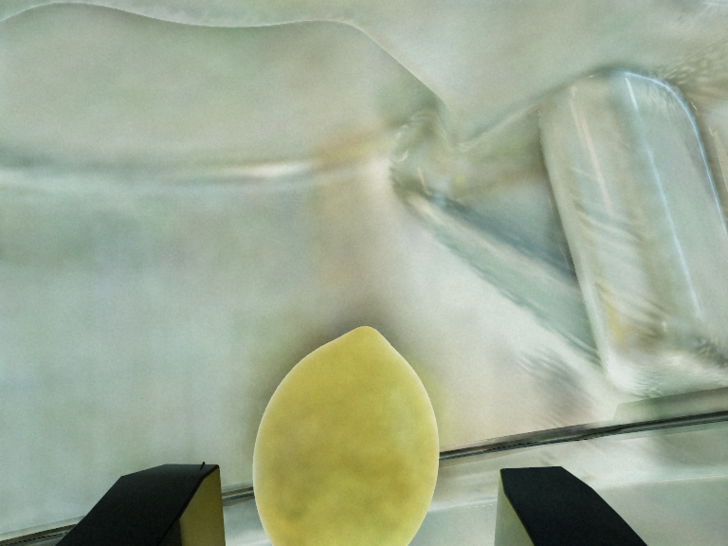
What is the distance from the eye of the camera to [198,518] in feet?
0.315

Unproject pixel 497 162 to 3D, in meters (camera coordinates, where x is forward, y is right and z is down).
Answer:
(0.152, 0.034, -0.029)

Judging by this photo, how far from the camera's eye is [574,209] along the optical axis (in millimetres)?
124

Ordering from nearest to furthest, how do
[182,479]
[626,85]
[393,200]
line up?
[182,479]
[626,85]
[393,200]

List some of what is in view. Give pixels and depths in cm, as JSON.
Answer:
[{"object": "yellow lemon", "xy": [377, 439], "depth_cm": 11.4}]

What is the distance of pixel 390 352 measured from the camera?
131 mm

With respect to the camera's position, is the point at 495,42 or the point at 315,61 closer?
the point at 495,42

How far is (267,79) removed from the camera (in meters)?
0.130

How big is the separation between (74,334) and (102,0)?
3.38 inches

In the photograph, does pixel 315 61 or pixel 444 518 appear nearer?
pixel 315 61

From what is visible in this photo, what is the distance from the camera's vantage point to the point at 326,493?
0.111 meters

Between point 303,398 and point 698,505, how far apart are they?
0.319 ft

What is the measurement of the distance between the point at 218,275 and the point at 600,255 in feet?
0.313

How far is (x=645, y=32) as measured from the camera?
10.9 centimetres

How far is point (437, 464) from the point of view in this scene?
4.96 inches

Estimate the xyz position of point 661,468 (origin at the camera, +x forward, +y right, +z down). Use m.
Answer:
(0.131, 0.066, 0.043)

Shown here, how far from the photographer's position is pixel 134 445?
0.140 meters

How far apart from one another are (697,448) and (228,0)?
12.6 centimetres
